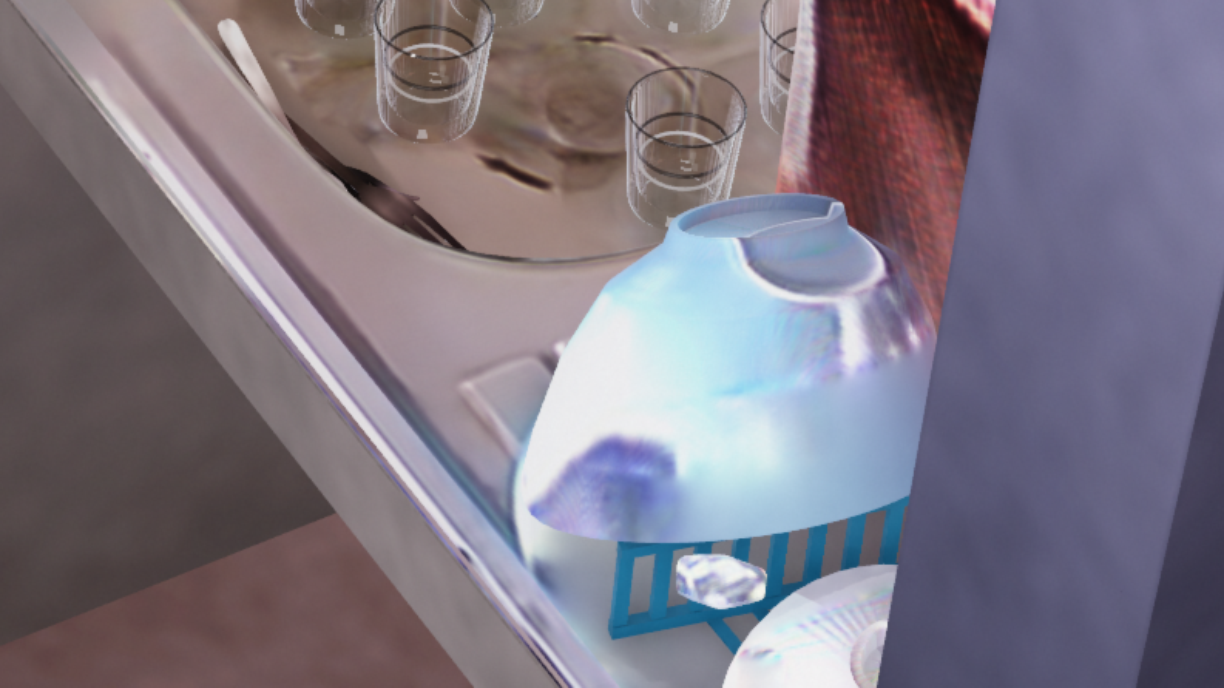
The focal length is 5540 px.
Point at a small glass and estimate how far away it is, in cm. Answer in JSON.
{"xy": [701, 141], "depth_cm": 264.9}
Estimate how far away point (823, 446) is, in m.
2.30
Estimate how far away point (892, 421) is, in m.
2.32
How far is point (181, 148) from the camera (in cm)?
253.5
